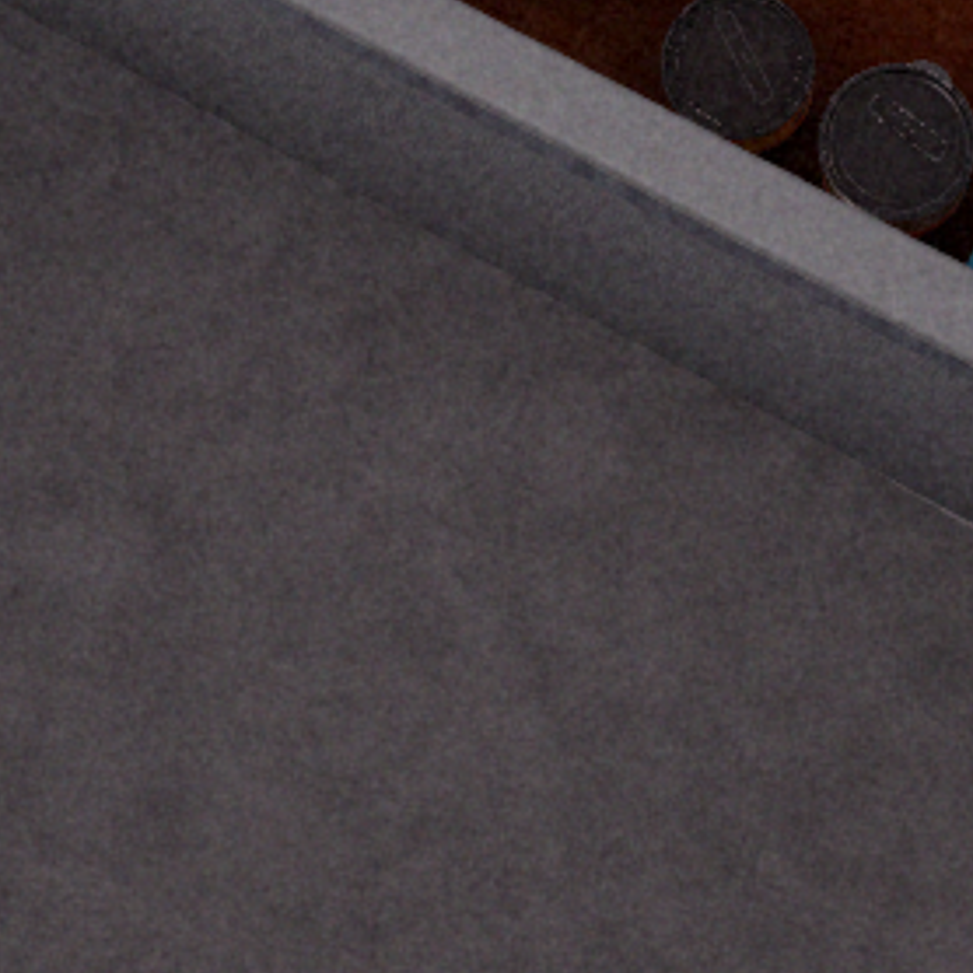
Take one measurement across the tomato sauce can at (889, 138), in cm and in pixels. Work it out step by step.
Actual size ≈ 6.8 cm
Edges: (826, 107), (969, 179)
Size in pixels = √((969 - 826)² + (179 - 107)²) = 160 px
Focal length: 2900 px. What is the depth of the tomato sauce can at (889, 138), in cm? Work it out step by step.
Distance from the camera = focal length · actual size / size in pixels = 2900 · 6.8 / 160 = 123.2 cm
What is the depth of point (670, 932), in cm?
202.2
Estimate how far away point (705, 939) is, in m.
2.019
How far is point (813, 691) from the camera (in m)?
2.035
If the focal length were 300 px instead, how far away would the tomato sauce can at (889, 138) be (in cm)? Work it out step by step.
Distance from the camera = focal length · actual size / size in pixels = 300 · 6.8 / 160 = 12.8 cm
